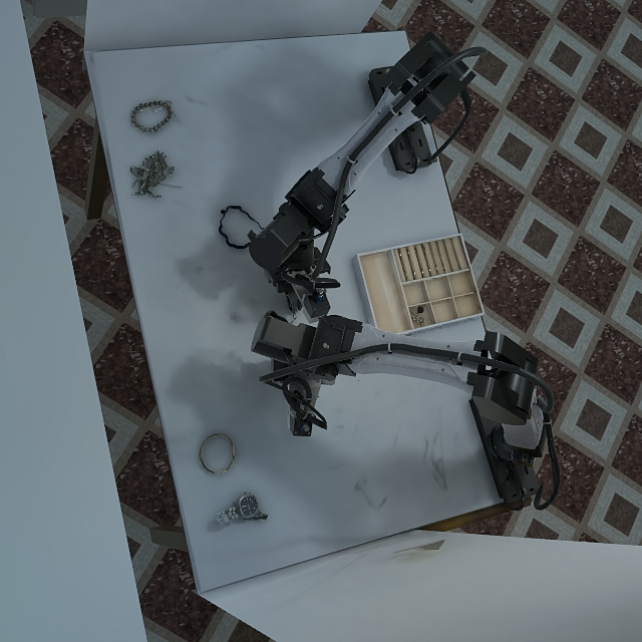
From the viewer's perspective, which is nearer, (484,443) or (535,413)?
(535,413)

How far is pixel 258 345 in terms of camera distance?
1282mm

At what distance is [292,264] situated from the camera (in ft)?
4.61

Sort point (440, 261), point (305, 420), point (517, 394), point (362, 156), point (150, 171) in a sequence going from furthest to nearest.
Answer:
point (440, 261), point (150, 171), point (305, 420), point (362, 156), point (517, 394)

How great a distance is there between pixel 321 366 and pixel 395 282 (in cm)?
39.5

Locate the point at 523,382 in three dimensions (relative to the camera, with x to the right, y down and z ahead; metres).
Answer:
(0.272, 0.083, 1.193)

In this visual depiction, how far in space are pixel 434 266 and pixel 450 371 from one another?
46.5 centimetres

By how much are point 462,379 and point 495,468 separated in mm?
447

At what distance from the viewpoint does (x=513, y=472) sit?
1.55m

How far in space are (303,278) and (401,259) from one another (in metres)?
0.26

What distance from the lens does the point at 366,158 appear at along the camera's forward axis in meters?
1.26

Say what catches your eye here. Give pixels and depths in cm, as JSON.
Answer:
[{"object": "jewelry tray", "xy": [380, 270], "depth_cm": 157.9}, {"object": "bead bracelet", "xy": [150, 129], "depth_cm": 150.3}, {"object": "metal watch", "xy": [245, 508], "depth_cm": 140.7}]

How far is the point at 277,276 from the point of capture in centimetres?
142.2

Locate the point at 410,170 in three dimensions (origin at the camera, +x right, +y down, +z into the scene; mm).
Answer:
(164, -277, 1622)

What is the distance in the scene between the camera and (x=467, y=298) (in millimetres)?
1619

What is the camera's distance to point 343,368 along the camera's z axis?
1.23 m

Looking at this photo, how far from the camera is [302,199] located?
4.350 ft

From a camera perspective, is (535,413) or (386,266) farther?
(386,266)
